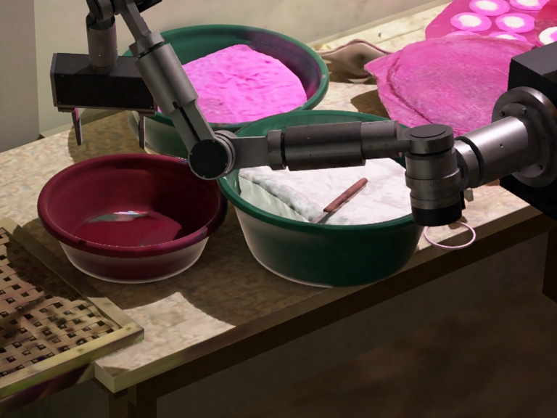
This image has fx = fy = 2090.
Question: Please determine how far apart the reddish-brown stick at [357, 187] and the spot at pixel [453, 113] are. Measure in feet. Return JSON.
Answer: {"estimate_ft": 1.2}

Question: Give me the depth of the reddish-brown stick at [357, 187]. Measure in feet. Return JSON.
Answer: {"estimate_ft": 11.3}

Question: Is the spot at pixel [83, 60] or is the spot at pixel [545, 234] the farther one from the camera? Return JSON.
Answer: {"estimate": "spot at pixel [545, 234]"}

Question: Range to the spot at pixel [191, 152], in feet? Return JSON.
Answer: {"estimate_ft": 10.0}

Question: From where this photo was taken, how far away is the dark red container at [101, 229], in feet? Return JSON.
Answer: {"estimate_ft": 11.5}

